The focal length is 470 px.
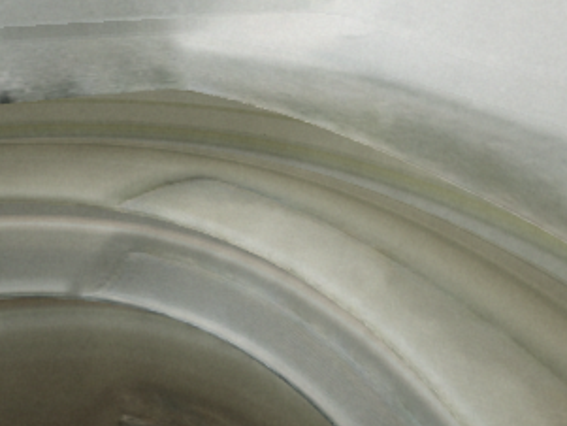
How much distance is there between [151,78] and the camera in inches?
6.90

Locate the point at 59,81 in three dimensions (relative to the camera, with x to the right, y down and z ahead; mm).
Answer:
(-80, -46, 164)

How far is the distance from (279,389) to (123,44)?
0.19 m

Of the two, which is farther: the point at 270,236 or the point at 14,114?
the point at 14,114

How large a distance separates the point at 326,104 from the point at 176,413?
0.26m

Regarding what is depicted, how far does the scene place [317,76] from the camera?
14.4 cm

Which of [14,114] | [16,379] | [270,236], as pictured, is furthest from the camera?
[16,379]

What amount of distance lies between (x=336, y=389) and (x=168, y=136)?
18.1cm

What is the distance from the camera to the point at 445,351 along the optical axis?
0.13m

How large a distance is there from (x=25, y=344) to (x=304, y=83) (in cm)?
25.7

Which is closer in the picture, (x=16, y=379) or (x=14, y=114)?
(x=14, y=114)

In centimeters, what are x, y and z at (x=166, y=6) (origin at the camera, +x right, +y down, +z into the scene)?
(-4.2, -7.2, 16.9)

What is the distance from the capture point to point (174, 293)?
0.738 feet

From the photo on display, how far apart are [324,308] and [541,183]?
0.10 m

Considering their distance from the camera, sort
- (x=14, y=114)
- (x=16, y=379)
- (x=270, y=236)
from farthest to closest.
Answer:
1. (x=16, y=379)
2. (x=14, y=114)
3. (x=270, y=236)

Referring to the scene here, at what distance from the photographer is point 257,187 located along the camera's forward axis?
204 mm

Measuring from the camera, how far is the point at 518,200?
10.3 cm

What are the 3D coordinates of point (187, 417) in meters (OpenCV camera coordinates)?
(-0.069, 0.144, 0.315)

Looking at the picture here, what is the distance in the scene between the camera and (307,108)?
0.495 feet

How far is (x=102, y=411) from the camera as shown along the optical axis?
325 mm

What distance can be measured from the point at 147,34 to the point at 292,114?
0.06m

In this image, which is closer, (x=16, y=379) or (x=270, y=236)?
(x=270, y=236)

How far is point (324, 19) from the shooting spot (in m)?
0.18
